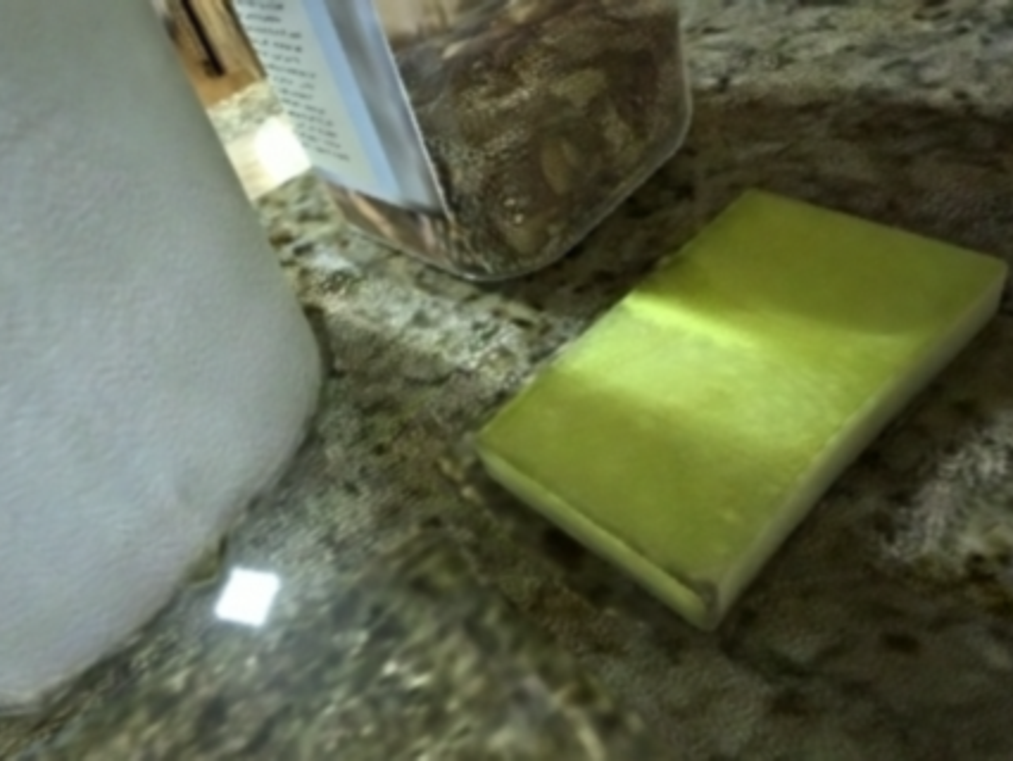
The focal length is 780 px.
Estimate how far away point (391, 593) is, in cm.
20.1
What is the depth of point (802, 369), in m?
0.185
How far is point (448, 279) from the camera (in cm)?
28.3
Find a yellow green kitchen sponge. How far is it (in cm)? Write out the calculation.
Pixel: (655, 388)
Edge pixels: (646, 279), (851, 461)
Size in the image = √((851 - 646)² + (461 - 279)²) = 274 px
Physical size ≈ 7.0 cm
Depth = focal length × physical size / size in the image = 780 × 7.0 / 274 = 19.9 cm
